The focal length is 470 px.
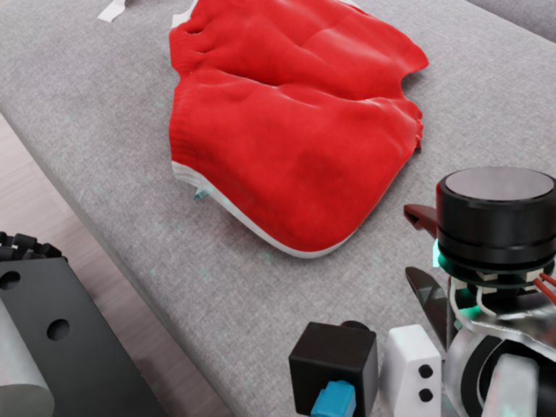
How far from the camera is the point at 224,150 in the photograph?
353 millimetres

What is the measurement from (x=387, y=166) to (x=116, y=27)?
0.398m

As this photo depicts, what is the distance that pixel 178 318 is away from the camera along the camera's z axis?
1.328ft

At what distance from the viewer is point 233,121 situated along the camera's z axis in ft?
1.159

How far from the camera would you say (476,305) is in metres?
0.187

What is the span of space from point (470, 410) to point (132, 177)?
1.208ft

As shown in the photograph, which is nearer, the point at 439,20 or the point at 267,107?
the point at 267,107

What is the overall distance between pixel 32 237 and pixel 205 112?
469 mm

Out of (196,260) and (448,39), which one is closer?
(196,260)

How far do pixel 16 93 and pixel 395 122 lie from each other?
44.8 cm

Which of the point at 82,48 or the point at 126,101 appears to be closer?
the point at 126,101

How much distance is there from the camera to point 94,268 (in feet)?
2.664

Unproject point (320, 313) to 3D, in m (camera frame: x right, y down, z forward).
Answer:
(0.033, 0.081, 0.366)

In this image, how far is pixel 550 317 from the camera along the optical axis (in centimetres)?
17.1

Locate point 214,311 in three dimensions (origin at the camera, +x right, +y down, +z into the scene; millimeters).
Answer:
(-52, 85, 390)

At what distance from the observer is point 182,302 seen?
40.4cm

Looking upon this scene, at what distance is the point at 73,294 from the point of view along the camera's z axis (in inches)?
23.78

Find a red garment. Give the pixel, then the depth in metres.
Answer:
(324, 93), 0.380 metres
